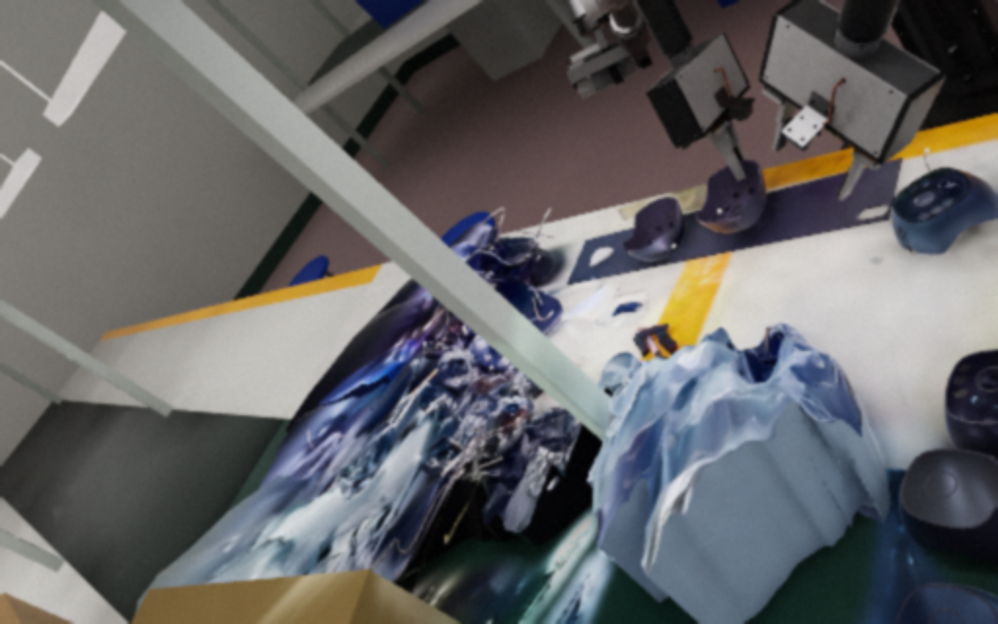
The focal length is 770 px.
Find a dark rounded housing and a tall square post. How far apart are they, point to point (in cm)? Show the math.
Dark rounded housing: pixel (965, 199), depth ≈ 77.4 cm
Tall square post: pixel (314, 147), depth ≈ 65.1 cm
Offset across the image ≈ 63.0 cm
Depth offset = 77.4 - 65.1 = 12.3 cm
Total distance = √(offset across the image² + depth offset²) = √(63.0² + 12.3²) = 64.2 cm
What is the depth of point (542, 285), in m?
1.329
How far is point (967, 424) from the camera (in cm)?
63.2
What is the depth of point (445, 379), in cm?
116.9
